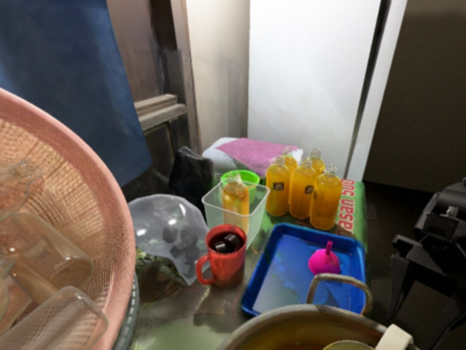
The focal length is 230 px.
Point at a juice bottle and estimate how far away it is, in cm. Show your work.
Location: (278, 169)
Opposite edges: (278, 155), (278, 215)
Span in pixels = 215 - 155 = 60 px
Real span ~ 16.2 cm
Distance from the camera = focal length * real span / span in pixels = 230 * 16.2 / 60 = 62.1 cm
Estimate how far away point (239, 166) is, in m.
0.75
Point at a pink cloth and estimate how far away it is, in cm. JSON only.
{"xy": [263, 157], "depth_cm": 74.5}
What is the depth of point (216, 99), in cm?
100.5
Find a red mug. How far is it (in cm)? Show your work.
Location: (234, 268)
Opposite edges: (218, 286), (224, 224)
Span in pixels = sqrt((224 - 218)**2 + (286 - 224)**2) = 62 px
Real span ~ 11.7 cm
Distance from the camera = focal length * real span / span in pixels = 230 * 11.7 / 62 = 43.4 cm
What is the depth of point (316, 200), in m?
0.54
